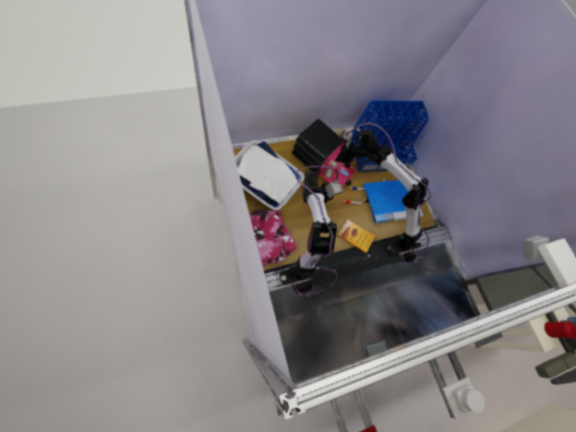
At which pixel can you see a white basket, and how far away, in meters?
(296, 186), 1.525 meters

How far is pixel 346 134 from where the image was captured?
1365mm

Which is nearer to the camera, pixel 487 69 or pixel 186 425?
pixel 487 69

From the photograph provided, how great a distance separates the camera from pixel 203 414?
1840 millimetres

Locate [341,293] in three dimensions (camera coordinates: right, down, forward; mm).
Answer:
(267, 387, 1482)

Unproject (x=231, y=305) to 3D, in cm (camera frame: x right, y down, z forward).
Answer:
(-40.0, 62.9, 209.0)

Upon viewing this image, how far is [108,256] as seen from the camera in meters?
2.062

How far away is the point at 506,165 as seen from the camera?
130.7cm

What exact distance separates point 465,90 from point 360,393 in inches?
58.62

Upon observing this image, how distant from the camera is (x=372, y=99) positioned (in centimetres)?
165.8

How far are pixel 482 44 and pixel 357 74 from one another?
533 millimetres

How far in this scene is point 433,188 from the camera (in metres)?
1.751

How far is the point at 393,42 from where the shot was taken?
4.267ft

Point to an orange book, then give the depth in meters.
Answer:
[364,237], 1.583 meters

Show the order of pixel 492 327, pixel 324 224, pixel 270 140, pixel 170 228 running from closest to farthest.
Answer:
pixel 492 327 < pixel 324 224 < pixel 270 140 < pixel 170 228

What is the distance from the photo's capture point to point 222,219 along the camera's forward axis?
7.531 feet

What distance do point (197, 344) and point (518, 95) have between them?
2.181m

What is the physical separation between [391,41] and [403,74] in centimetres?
28.1

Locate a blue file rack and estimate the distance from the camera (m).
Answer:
(381, 104), 1.557 m

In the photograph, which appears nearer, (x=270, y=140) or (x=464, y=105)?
(x=464, y=105)
